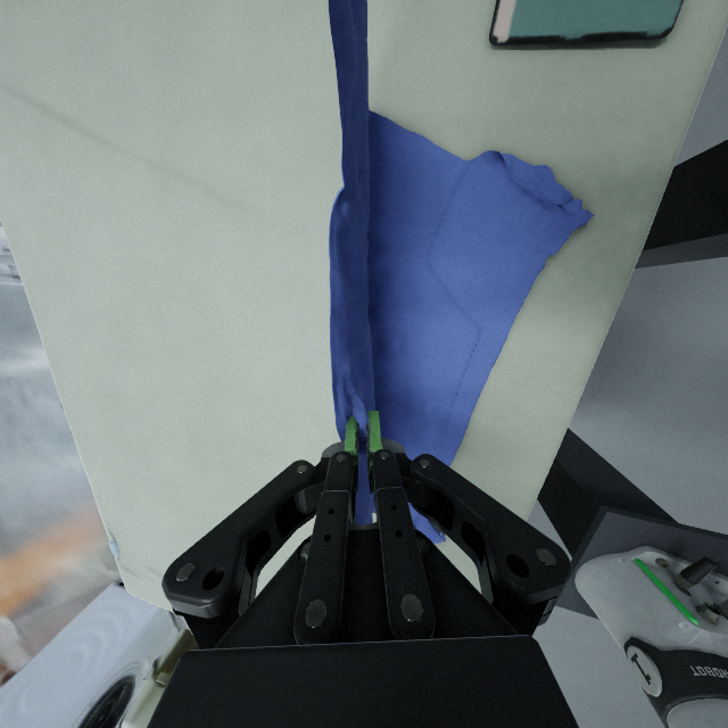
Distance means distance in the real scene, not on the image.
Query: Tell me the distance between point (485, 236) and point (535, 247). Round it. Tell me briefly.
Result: They're about 7 cm apart.
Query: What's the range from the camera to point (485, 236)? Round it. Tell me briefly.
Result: Roughly 31 cm.
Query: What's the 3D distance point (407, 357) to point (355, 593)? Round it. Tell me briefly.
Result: Just about 33 cm.
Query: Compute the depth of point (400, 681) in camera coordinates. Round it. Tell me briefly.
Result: Point (400, 681) sits about 3 cm away.
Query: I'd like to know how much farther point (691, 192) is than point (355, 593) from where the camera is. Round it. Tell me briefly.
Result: The gap is 30 cm.
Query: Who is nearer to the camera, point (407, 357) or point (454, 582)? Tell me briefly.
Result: Should be point (454, 582).
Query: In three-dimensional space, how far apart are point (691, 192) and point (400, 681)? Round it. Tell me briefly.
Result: Straight line: 69 cm.
